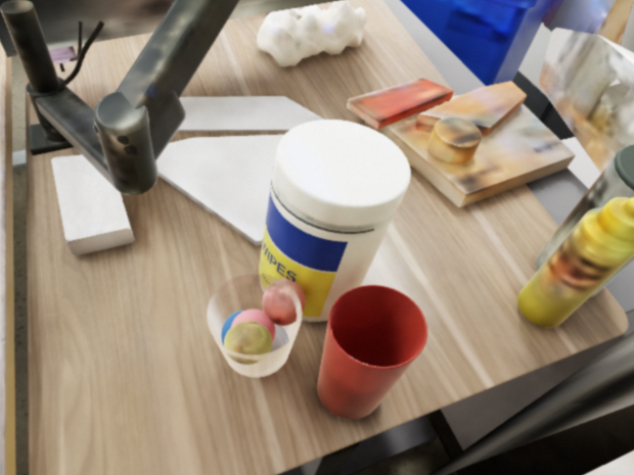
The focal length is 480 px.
Question: how far is it the white flat box at (106, 224) to the red cup at (360, 331)
Answer in cm.
Answer: Close to 32.4 centimetres.

Question: How far does the camera sit from the surface at (6, 177), in cm?
Answer: Close to 58.4 centimetres.

Question: How much distance separates the camera from the yellow bottle at (617, 238), in cm?
Answer: That's 45.1 centimetres.

Question: Distance of the white flat box at (106, 224) from the lens, in cm?
Answer: About 56.2 centimetres from the camera.

Question: How far away from the viewer does the red cup at (360, 331) sit, in cm?
Answer: Close to 48.3 centimetres.

